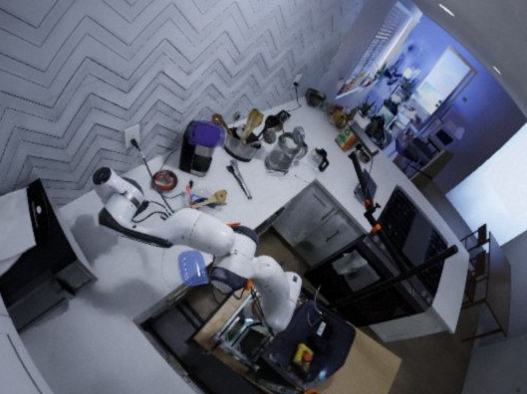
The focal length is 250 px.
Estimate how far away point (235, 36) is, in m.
1.02
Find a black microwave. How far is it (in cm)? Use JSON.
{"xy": [53, 259], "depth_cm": 60.6}
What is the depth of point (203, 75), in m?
1.09
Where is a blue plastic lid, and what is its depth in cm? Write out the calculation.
Location: (190, 265)
Endpoints: (179, 271), (205, 265)
Apparent size = √((205 - 179)² + (271 - 265)²) = 27 px
True size ≈ 11.9 cm
Depth = focal length × true size / apparent size = 250 × 11.9 / 27 = 110.2 cm
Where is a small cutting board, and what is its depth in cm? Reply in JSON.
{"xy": [20, 232], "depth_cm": 58.1}
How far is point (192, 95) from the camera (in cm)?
115.3
